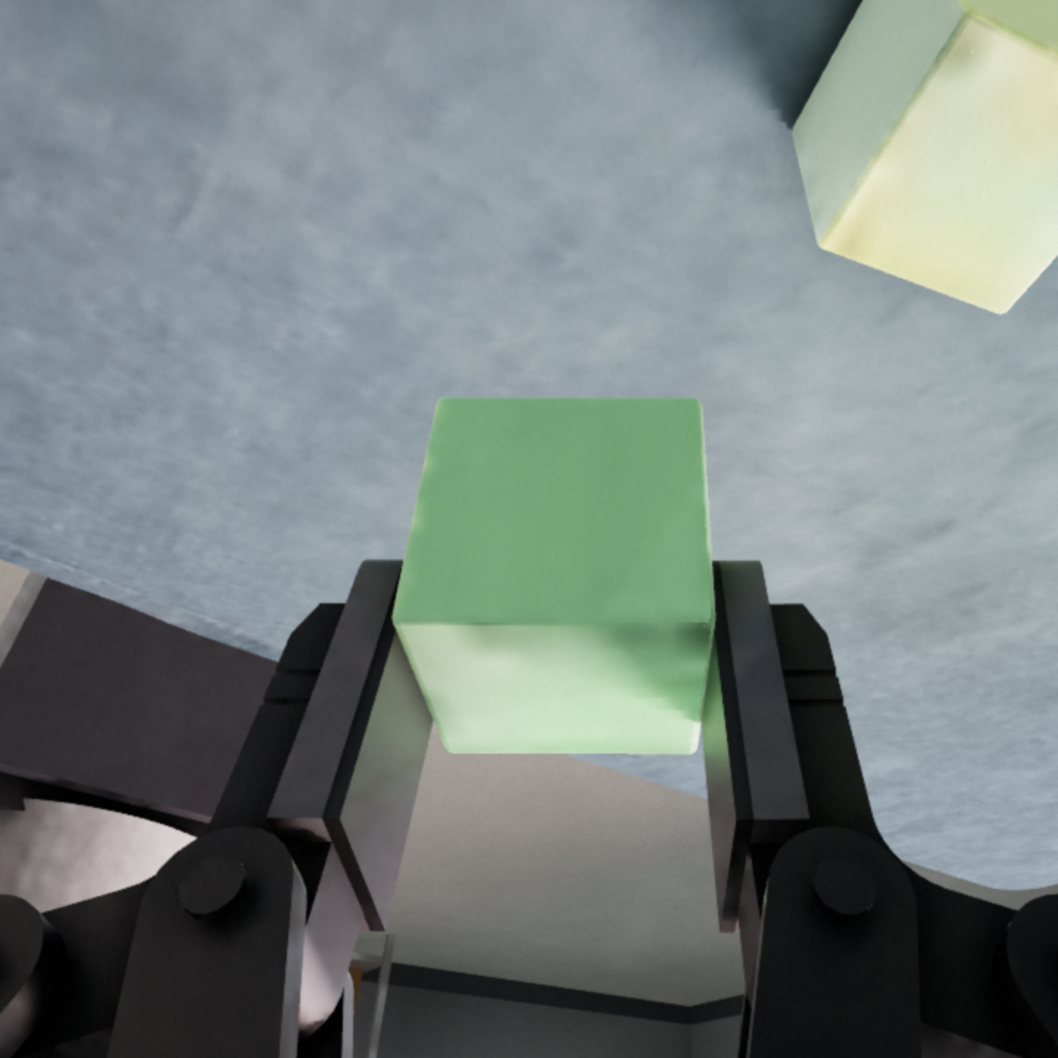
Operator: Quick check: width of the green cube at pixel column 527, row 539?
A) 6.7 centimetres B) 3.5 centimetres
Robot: B) 3.5 centimetres
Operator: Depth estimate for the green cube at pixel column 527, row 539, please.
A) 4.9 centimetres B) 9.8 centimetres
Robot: B) 9.8 centimetres
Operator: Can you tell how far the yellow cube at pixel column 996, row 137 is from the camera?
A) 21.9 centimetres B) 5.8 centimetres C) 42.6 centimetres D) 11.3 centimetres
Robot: D) 11.3 centimetres
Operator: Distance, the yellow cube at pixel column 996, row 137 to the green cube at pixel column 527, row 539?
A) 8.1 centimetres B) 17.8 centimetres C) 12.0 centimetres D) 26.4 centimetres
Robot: A) 8.1 centimetres
